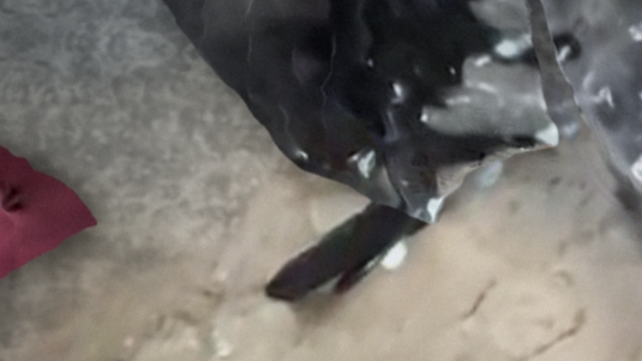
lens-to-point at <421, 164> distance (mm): 401
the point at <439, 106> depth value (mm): 416
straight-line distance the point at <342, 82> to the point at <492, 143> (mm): 66
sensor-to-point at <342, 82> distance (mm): 398
